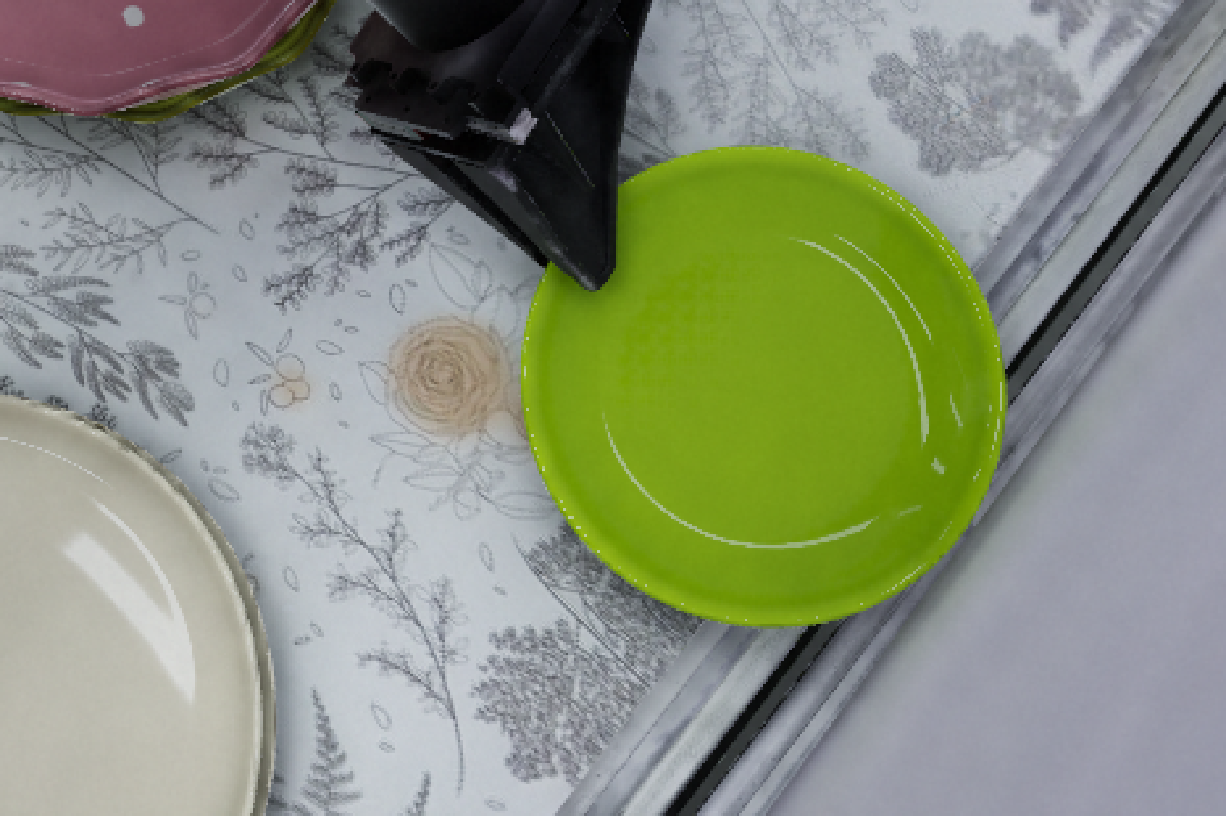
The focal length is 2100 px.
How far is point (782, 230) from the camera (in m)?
0.681
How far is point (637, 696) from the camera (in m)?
0.651
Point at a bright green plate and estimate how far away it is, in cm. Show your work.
Pixel: (822, 375)
Endpoints: (606, 565), (923, 213)
Size in the image = √((923 - 606)² + (565 - 213)²) = 474 px
Actual size ≈ 15.2 cm
Distance from the camera = focal length × actual size / size in the image = 2100 × 15.2 / 474 = 67.3 cm
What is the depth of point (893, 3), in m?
0.715
